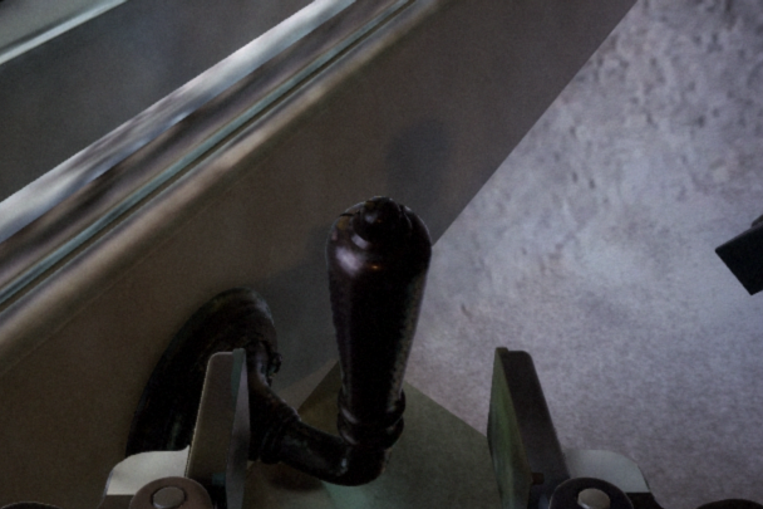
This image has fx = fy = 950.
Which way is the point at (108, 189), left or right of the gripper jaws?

From what I can see, left.

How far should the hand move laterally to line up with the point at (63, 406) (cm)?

About 6.8 cm to the left.

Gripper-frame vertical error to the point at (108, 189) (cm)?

That's 1.6 cm up, gripper frame.

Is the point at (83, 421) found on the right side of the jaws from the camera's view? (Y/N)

N.

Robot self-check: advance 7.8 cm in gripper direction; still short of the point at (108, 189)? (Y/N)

N.

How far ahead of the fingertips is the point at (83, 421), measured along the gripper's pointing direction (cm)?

Looks like 2.8 cm.

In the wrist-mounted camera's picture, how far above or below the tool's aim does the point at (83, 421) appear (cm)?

3.0 cm down.

